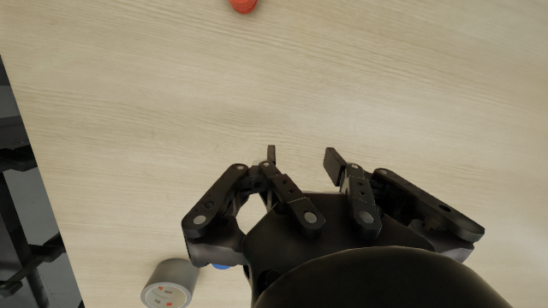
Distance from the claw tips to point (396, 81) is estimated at 0.21 meters.
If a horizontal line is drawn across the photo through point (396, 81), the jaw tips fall below it.
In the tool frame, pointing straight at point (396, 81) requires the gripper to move up.
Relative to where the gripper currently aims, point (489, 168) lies 0.40 meters right and 0.10 meters down.
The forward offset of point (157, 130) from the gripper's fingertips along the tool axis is 0.09 meters.
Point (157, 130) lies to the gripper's left.
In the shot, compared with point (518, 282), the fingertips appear higher.
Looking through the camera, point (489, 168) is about 0.33 meters away.
